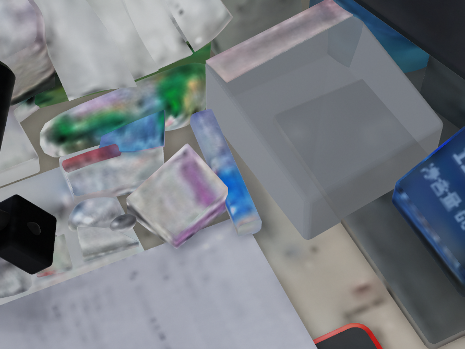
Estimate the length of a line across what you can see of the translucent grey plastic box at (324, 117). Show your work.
Physical size ≈ 15.8 cm
Edge pixels: (259, 33), (384, 194)
Size in the image = √((384 − 259)² + (194 − 33)²) = 204 px
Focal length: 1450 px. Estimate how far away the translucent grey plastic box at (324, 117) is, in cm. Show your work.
Depth = focal length × physical size / size in the image = 1450 × 15.8 / 204 = 112.3 cm
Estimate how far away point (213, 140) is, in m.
1.125
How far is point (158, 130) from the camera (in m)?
1.124
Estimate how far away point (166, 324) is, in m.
1.046
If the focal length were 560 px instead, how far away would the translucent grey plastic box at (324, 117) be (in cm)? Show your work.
Depth = focal length × physical size / size in the image = 560 × 15.8 / 204 = 43.4 cm
